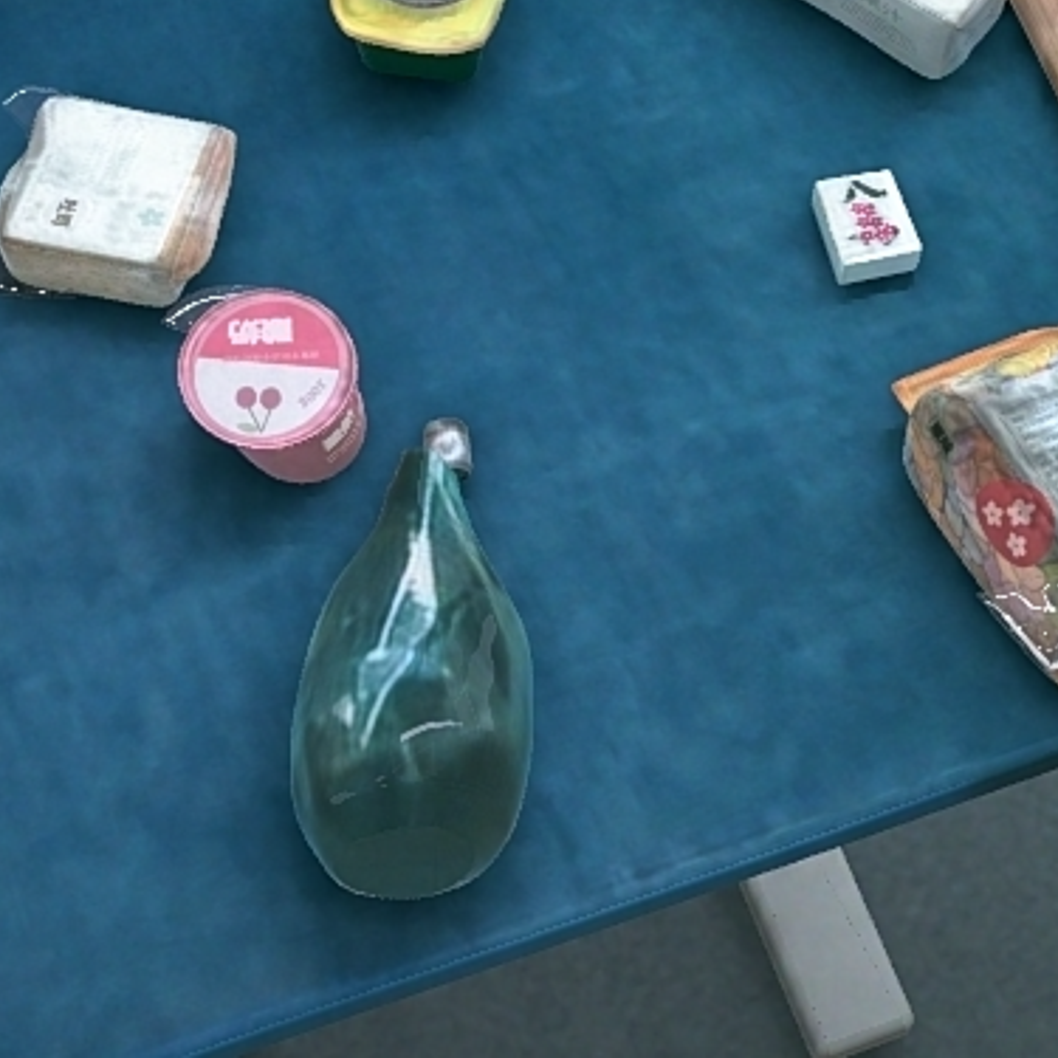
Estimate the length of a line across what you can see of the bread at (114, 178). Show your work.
Physical span ≈ 8.5 cm
Endpoints: (96, 295), (126, 107)
Span in the image = √((126 − 96)² + (295 − 107)²) = 190 px
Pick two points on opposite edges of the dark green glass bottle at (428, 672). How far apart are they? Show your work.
Physical span ≈ 9.2 cm
Endpoints: (302, 672), (533, 672)
Span in the image = 533 − 302 = 231 px
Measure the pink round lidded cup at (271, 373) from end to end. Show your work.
Physical span ≈ 9.0 cm
Endpoints: (197, 319), (363, 439)
Span in the image = √((363 − 197)² + (439 − 319)²) = 205 px
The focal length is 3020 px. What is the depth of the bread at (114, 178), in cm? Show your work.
Distance = focal length × physical span ÷ span in the image = 3020 × 8.5 ÷ 190 = 135.1 cm
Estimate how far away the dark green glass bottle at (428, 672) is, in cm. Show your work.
Distance = focal length × physical span ÷ span in the image = 3020 × 9.2 ÷ 231 = 120.3 cm
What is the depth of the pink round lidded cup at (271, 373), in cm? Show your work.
Distance = focal length × physical span ÷ span in the image = 3020 × 9.0 ÷ 205 = 132.6 cm
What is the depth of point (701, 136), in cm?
137.4
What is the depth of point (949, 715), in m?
1.253
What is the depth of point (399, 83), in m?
1.390
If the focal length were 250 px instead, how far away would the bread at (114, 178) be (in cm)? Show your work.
Distance = focal length × physical span ÷ span in the image = 250 × 8.5 ÷ 190 = 11.2 cm
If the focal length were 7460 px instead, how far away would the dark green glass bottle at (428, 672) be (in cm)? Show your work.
Distance = focal length × physical span ÷ span in the image = 7460 × 9.2 ÷ 231 = 297.1 cm
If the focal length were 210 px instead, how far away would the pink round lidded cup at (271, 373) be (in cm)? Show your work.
Distance = focal length × physical span ÷ span in the image = 210 × 9.0 ÷ 205 = 9.2 cm
